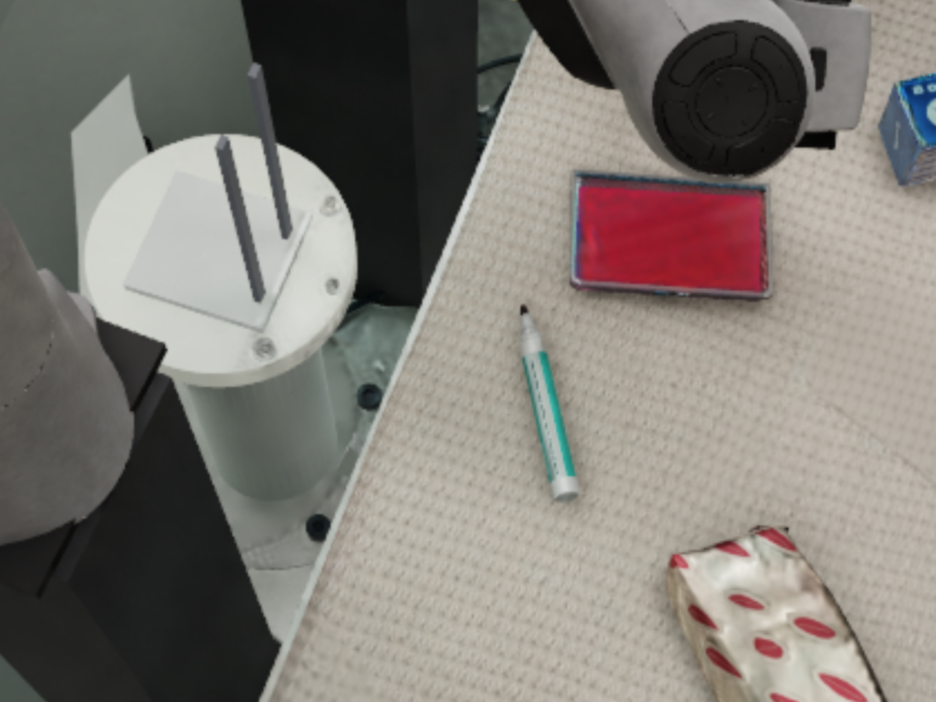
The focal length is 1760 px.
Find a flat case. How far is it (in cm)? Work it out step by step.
Location: (608, 220)
Opposite edges: (569, 229), (772, 242)
Size in the image = √((772 - 569)² + (242 - 229)²) = 203 px
Real size ≈ 12.7 cm
Depth = focal length × real size / size in the image = 1760 × 12.7 / 203 = 110.1 cm
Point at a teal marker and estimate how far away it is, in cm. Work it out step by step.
Location: (559, 459)
Opposite edges: (521, 304), (567, 500)
Size in the image = √((567 - 521)² + (500 - 304)²) = 201 px
Real size ≈ 12.7 cm
Depth = focal length × real size / size in the image = 1760 × 12.7 / 201 = 111.2 cm
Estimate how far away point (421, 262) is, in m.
1.646
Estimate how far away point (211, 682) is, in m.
1.448
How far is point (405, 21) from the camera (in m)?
1.293
